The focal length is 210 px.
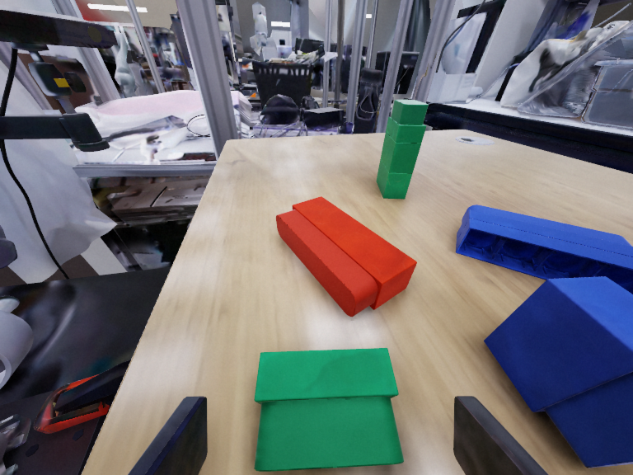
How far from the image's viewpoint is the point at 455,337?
0.143 metres

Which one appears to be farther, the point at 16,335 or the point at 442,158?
the point at 442,158

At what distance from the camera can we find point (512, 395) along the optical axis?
0.117m

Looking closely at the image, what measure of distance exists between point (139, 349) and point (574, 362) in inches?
9.16

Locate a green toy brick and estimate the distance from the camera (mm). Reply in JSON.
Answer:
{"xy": [299, 430], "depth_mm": 84}

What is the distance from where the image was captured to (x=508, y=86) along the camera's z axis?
2.751 feet

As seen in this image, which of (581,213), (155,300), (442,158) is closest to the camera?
(155,300)

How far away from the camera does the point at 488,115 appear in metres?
0.745

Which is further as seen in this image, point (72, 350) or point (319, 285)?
point (72, 350)

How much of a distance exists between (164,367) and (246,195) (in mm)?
227

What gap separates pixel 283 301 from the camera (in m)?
0.164

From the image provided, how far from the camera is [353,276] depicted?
0.477 feet

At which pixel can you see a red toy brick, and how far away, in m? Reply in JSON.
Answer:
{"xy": [338, 236], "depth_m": 0.179}

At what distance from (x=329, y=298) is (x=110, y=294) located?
280mm

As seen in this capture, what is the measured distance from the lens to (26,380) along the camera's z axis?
18.5cm

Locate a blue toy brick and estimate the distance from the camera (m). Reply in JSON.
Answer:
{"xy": [555, 228], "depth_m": 0.193}

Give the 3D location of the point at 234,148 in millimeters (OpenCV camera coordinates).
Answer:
(-197, -215, 501)

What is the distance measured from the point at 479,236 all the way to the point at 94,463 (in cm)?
32.1

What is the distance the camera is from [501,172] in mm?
387

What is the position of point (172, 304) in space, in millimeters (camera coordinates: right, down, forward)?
(-111, 52, 161)
